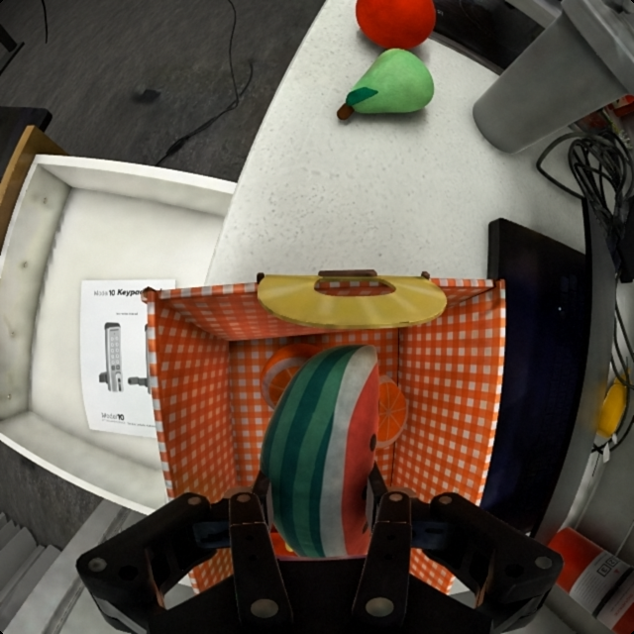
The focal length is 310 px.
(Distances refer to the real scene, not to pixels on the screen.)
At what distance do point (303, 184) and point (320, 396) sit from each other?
0.582ft

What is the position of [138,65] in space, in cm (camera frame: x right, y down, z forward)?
(-89.6, -125.9, 98.6)

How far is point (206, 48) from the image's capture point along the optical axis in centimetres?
103.6

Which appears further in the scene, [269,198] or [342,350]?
[269,198]

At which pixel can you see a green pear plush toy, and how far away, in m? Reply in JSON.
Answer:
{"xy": [403, 77], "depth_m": 0.194}

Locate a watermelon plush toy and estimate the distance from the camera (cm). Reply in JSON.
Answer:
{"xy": [343, 411], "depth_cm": 11.8}

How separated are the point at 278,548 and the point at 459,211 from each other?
330 millimetres

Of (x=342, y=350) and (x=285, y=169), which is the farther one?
(x=285, y=169)

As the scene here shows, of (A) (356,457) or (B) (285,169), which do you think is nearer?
(A) (356,457)

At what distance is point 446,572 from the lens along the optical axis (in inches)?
6.10

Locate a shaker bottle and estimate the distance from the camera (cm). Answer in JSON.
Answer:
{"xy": [550, 104], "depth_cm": 16.2}

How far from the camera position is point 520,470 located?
248 millimetres

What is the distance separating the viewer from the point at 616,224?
261mm

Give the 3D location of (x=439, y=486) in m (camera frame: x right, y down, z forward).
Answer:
(0.086, 0.120, 0.182)

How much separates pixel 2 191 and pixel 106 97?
1.338m

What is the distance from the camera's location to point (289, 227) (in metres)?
0.230

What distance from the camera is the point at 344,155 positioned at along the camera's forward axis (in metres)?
0.236

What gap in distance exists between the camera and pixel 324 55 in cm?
23.3

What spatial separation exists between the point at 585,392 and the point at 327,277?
211 mm

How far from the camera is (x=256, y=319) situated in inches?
6.81
